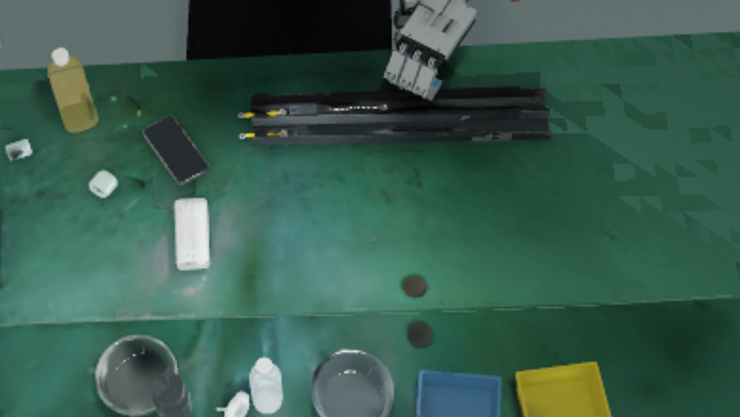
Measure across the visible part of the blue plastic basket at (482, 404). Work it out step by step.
Real size ~ 14.9 cm
Edges: (416, 398), (500, 405)
Size in the image = sqrt((500 - 416)**2 + (405 - 398)**2) = 84 px
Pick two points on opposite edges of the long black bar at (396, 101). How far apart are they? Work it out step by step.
Real size ~ 60.0 cm
Edges: (251, 105), (543, 97)
Size in the image = sqrt((543 - 251)**2 + (105 - 97)**2) = 292 px
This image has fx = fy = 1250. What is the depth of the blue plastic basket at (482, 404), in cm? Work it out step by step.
Distance from the camera = focal length * real size / size in the image = 1250 * 14.9 / 84 = 221.7 cm
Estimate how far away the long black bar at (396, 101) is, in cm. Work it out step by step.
Distance from the camera = focal length * real size / size in the image = 1250 * 60.0 / 292 = 256.8 cm
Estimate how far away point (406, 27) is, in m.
2.355
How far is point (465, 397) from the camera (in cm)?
231.1
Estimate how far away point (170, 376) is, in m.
2.168
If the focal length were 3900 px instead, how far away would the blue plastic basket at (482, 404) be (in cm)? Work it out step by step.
Distance from the camera = focal length * real size / size in the image = 3900 * 14.9 / 84 = 691.8 cm
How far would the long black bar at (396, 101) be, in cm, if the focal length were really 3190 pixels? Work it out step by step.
Distance from the camera = focal length * real size / size in the image = 3190 * 60.0 / 292 = 655.5 cm
